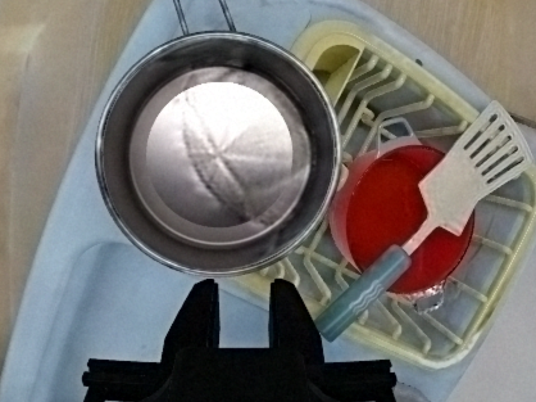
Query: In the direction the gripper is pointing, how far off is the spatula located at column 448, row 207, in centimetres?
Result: Looks like 5.2 cm.
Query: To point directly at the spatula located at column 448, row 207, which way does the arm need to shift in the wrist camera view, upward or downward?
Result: Nudge it up.
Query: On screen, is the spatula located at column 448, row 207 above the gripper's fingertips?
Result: Yes.
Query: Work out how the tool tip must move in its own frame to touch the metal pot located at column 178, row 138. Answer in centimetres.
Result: It's 2.8 cm left, 5.5 cm up and 5.3 cm forward in the gripper's frame.
